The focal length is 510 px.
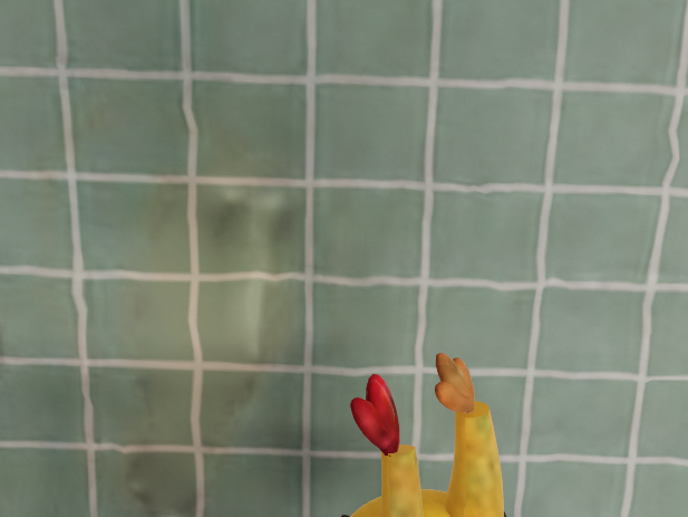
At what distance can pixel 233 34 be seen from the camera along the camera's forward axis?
19.7cm

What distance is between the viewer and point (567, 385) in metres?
0.22

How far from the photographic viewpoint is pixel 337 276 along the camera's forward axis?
0.21 metres

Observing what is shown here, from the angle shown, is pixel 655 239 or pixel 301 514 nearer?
pixel 655 239

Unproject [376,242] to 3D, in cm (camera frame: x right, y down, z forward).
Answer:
(1.3, -0.6, 21.0)

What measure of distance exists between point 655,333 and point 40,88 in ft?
0.88

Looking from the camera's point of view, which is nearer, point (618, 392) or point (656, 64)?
point (656, 64)

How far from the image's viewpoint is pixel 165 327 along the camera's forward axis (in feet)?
0.71

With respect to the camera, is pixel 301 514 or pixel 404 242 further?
pixel 301 514

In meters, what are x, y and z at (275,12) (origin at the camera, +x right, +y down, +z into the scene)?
(-0.026, -0.093, 0.195)

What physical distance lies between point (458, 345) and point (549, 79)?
4.39 inches

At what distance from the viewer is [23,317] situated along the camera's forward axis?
218 millimetres

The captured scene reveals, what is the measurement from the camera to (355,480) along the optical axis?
0.744ft

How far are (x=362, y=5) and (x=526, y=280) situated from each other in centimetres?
12.6

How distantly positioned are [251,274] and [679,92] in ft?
0.60

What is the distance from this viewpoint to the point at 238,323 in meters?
0.22

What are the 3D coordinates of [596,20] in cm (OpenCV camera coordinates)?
(9.6, -9.0, 19.4)

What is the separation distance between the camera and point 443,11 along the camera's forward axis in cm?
19.5

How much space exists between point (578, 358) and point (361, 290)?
0.318ft

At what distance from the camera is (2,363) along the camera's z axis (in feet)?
0.73

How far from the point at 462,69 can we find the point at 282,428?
0.17 m
